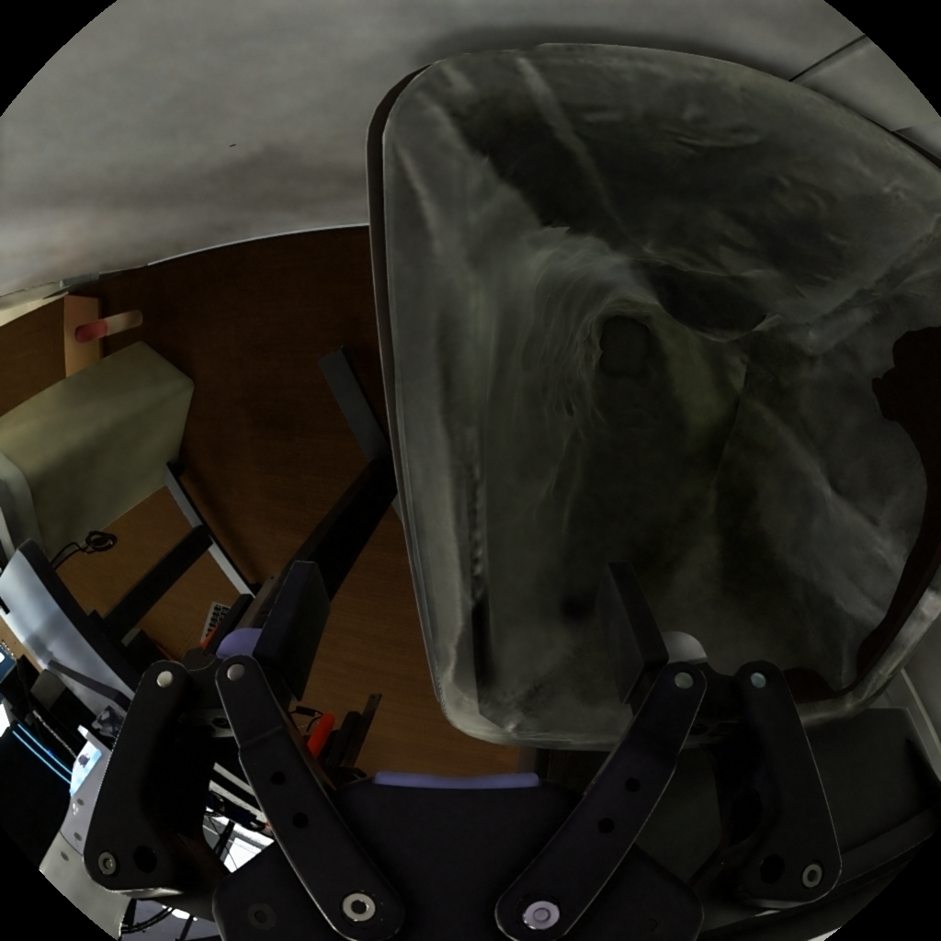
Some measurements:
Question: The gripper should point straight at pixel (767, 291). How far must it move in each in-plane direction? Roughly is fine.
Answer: Right by 22cm, then up by 10cm

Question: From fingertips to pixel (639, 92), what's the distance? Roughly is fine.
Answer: Around 17cm

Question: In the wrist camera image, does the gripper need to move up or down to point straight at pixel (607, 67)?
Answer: Up

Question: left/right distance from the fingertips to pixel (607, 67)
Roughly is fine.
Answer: Right by 5cm

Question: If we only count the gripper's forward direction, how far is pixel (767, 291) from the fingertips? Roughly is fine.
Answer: Around 16cm

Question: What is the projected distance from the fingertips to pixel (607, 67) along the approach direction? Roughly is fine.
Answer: Around 4cm

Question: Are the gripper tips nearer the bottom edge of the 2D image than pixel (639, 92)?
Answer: Yes

